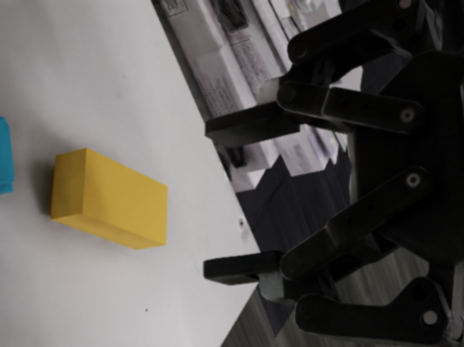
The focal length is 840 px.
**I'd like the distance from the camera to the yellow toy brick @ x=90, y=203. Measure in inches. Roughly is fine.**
15

